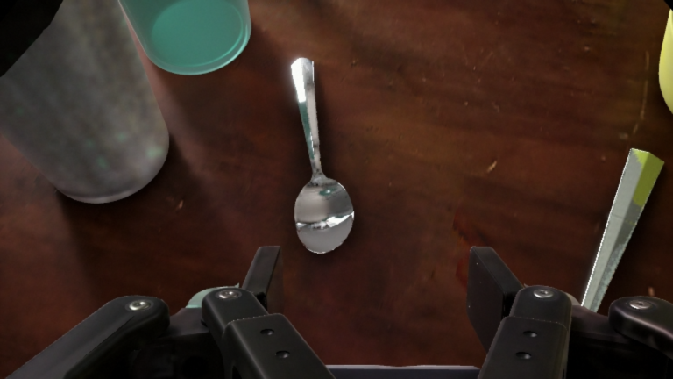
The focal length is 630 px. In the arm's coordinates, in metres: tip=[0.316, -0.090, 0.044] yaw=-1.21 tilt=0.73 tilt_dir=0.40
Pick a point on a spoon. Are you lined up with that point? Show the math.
Spoon: pixel (328, 219)
Going straight down, the gripper lands at: (367, 362)
Gap right in the picture ≈ -0.019 m
Gap up in the picture ≈ 0.072 m
Picture right, in the arm's axes = (cos(yaw), sin(yaw)) = (cos(-1.21), sin(-1.21)) = (0.353, -0.936)
Picture up, in the arm's axes = (-sin(yaw), cos(yaw)) = (0.936, 0.353)
Move = gap right × picture right + gap up × picture up = -0.019 × (0.353, -0.936) + 0.072 × (0.936, 0.353) = (0.061, 0.043) m
New position = tip + move = (0.316, -0.090) + (0.061, 0.043) = (0.377, -0.047) m
Distance to move = √(0.061² + 0.043²) = 0.075 m
Lined up (within 0.02 m)? 0.075 ≥ 0.02, so no
